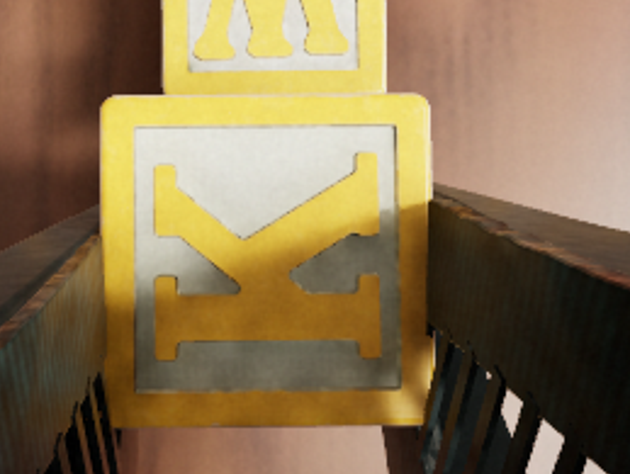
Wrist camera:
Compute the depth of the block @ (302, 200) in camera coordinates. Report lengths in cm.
7.7cm

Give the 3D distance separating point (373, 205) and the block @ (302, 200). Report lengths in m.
0.006m

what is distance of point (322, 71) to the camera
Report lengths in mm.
111mm

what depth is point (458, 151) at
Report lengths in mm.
145mm

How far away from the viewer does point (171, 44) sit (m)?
0.109m

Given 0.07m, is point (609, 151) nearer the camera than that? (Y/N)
N

